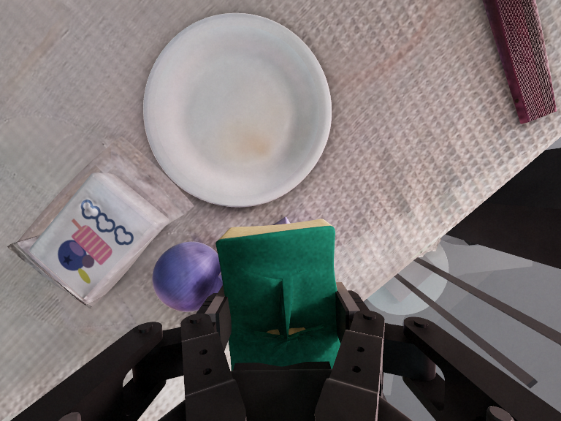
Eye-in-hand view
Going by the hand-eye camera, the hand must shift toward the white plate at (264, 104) up.
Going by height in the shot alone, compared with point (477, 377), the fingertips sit higher.
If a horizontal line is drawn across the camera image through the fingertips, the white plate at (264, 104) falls above it.
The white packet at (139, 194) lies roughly 6.6 in from the fingertips.
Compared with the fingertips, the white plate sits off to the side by 0.7 in to the left.
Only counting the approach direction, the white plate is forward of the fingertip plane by 4.3 in.
